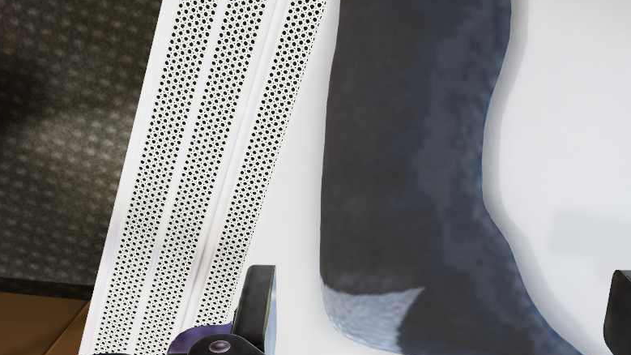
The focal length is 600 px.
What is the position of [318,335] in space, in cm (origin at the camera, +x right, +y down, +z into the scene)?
(0.2, 7.9, 30.1)

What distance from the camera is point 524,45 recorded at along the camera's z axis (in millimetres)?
259

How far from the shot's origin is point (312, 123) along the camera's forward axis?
272mm

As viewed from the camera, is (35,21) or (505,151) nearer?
(505,151)

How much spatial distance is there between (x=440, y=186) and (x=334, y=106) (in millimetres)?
57

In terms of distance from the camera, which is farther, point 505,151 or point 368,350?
point 368,350

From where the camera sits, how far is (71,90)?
1061 mm

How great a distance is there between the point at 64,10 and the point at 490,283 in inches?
37.77

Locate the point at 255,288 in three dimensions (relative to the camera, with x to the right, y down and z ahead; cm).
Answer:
(-1.4, 2.5, 13.8)

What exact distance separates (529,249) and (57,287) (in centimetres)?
107.8

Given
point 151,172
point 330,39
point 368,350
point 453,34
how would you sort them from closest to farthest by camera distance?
1. point 453,34
2. point 330,39
3. point 368,350
4. point 151,172

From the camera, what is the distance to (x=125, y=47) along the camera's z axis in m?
1.04

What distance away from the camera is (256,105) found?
44.1 centimetres

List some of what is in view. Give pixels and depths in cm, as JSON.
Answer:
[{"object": "dark sock", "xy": [404, 248], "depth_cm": 26.5}]

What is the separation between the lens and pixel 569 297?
291 millimetres

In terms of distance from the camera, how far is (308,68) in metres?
0.27

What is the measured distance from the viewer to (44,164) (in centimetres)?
109.9

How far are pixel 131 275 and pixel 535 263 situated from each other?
32.2cm
